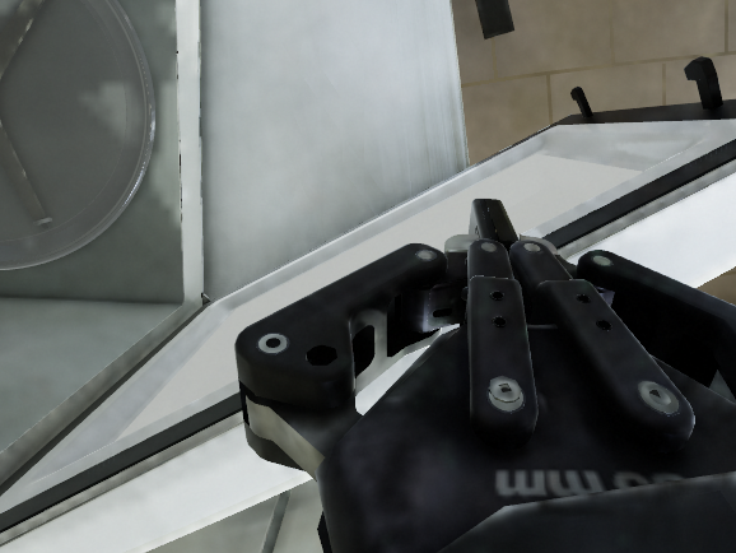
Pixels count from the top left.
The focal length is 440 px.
The range from the camera to the point at x=443, y=452 is seven centimetres.
distance from the point at x=172, y=246 to the point at x=429, y=84 is roughly twenty-nine centimetres
The estimated depth of the point at x=681, y=289 from the camera is ten centimetres.
Between the point at x=172, y=240 and the point at x=557, y=1, the one lying at greater depth is the point at x=557, y=1.
From the lens, the point at x=172, y=246 is about forty-three centimetres away.
The point at x=429, y=84 appears at a camera distance of forty-one centimetres.
